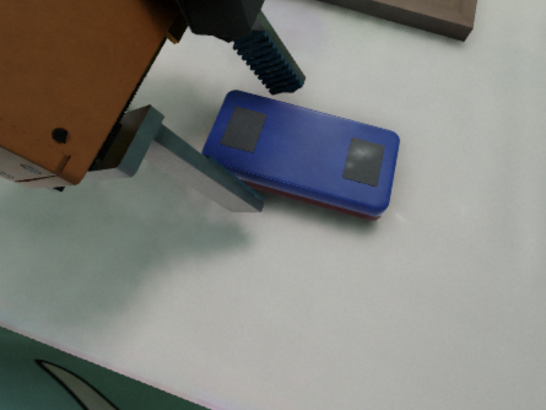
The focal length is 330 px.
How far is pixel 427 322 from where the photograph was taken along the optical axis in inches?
7.19

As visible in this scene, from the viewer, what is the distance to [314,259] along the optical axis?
194 mm

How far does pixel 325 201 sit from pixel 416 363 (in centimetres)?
9.9

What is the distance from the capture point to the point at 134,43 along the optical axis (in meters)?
0.109

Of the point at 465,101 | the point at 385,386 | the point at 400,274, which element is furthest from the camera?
the point at 465,101

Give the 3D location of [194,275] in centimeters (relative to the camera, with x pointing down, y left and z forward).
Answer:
(4.0, 4.4, 18.9)

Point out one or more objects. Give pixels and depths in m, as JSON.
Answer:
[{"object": "eraser", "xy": [276, 139], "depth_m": 0.195}]

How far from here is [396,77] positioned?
24.4 cm

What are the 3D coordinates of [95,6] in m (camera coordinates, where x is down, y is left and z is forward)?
(-0.059, 0.053, 0.100)

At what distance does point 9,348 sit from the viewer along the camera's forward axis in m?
0.288

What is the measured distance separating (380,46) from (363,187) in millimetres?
138

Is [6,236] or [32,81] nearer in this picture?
[32,81]

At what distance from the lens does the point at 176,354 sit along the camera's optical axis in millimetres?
175

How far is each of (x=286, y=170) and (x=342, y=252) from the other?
5.9 centimetres

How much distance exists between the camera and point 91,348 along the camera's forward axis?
0.175 metres

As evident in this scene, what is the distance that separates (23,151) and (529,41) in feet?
1.132

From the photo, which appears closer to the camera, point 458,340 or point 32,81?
point 32,81

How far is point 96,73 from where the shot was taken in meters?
0.100
